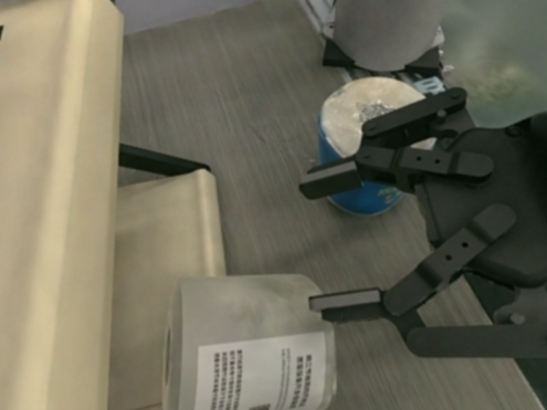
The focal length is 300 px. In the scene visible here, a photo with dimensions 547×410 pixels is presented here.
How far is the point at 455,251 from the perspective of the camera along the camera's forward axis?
0.13 meters

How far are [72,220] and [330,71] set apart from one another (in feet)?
1.41

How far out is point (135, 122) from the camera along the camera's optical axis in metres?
0.46

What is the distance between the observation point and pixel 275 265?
13.41 inches

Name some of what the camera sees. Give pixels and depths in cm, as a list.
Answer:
- gray paper roll (216,325): 19.5 cm

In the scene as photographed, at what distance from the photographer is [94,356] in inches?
4.41

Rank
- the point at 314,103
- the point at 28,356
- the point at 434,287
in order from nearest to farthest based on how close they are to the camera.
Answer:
1. the point at 28,356
2. the point at 434,287
3. the point at 314,103

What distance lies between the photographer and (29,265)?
113mm

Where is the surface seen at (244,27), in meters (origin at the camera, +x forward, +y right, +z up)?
(0.523, -0.044, 0.304)

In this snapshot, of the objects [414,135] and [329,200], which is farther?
[329,200]

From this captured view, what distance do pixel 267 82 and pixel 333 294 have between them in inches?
15.33

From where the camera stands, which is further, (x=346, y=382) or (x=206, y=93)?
(x=206, y=93)

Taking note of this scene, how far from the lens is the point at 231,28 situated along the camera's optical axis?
525 mm

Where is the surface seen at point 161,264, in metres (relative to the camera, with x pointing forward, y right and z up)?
(0.330, -0.114, -0.062)

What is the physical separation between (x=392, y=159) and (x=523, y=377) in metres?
0.27

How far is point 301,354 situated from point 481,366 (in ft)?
0.66

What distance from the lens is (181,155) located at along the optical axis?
42.1 centimetres

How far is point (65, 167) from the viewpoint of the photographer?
129 mm
